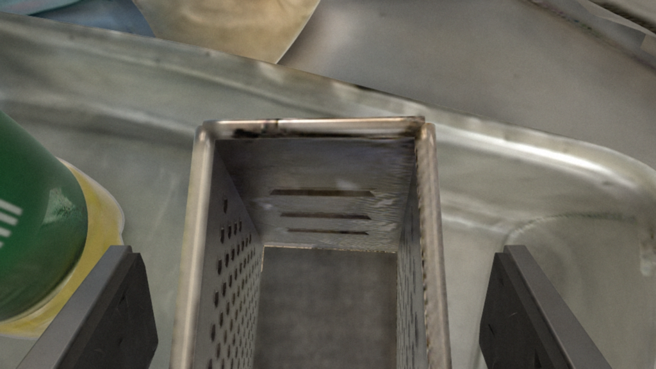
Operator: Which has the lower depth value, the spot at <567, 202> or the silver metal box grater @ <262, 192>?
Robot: Between the spot at <567, 202> and the silver metal box grater @ <262, 192>, the one closer to the camera is the silver metal box grater @ <262, 192>.
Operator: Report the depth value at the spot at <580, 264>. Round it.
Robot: The spot at <580, 264> sits 0.22 m from the camera.
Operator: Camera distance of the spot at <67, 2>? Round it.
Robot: From the lens, the spot at <67, 2> is about 0.27 m away.
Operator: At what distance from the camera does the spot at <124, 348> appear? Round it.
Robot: The distance between the lens and the spot at <124, 348> is 0.09 m.
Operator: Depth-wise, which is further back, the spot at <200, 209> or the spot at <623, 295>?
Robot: Between the spot at <200, 209> and the spot at <623, 295>, the more distant from the lens is the spot at <623, 295>.
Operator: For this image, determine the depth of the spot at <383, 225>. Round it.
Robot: The estimated depth of the spot at <383, 225> from the camera is 0.17 m.
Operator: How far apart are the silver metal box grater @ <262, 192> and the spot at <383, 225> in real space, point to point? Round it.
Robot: The distance from the silver metal box grater @ <262, 192> to the spot at <383, 225> is 0.05 m.
